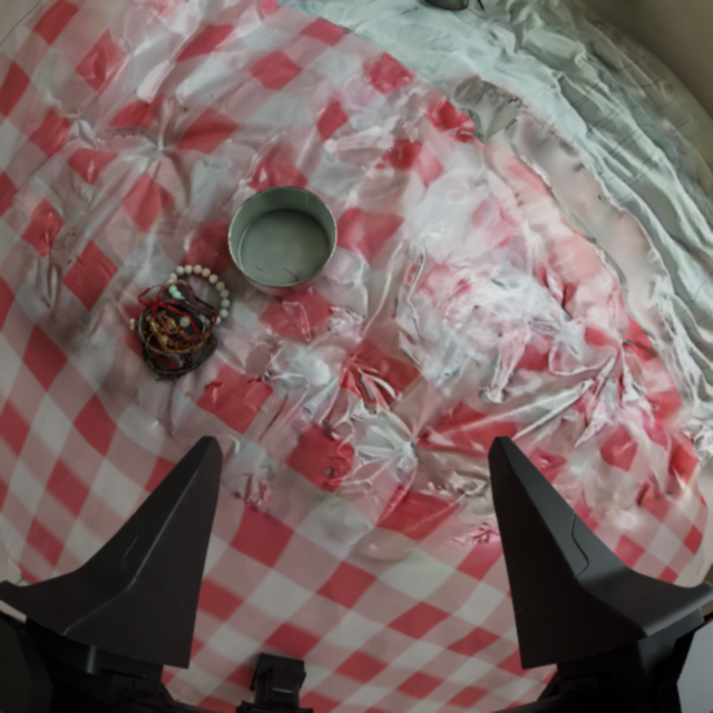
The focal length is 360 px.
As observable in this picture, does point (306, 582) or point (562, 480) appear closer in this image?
point (306, 582)

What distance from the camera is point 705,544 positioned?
0.346 metres

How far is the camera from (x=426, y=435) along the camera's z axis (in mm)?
381

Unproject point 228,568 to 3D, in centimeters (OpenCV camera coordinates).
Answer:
(-14.7, 24.4, 34.8)

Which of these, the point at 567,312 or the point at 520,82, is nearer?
the point at 567,312

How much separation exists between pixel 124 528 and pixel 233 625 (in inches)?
16.47

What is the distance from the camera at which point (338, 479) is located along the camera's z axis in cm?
36.7

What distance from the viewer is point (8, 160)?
0.274 meters

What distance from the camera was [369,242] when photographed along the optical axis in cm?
37.6

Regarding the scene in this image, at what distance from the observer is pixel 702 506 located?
36.9 centimetres

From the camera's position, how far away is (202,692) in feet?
1.098

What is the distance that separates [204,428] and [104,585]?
31.5cm

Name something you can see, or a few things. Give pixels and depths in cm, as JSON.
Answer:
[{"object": "beaded bracelet", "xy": [220, 284], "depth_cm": 34.2}, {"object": "black studded bracelet", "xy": [212, 338], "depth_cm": 34.2}, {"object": "open metal tin", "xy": [302, 240], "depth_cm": 36.3}]

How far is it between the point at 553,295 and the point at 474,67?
0.383m

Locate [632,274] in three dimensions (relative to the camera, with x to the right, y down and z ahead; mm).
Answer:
(445, -132, 455)

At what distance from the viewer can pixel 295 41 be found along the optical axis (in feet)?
1.189

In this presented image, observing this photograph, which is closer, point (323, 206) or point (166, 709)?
point (166, 709)

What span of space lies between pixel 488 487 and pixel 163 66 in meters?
0.668
